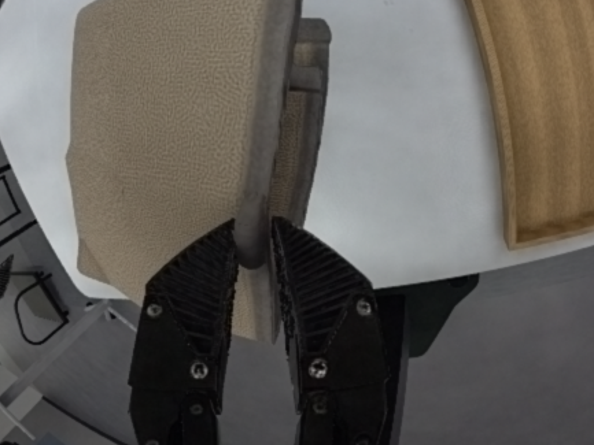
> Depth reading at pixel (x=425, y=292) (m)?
about 0.945 m
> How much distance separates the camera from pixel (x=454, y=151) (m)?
about 0.293 m
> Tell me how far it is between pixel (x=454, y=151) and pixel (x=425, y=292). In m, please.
about 0.745 m
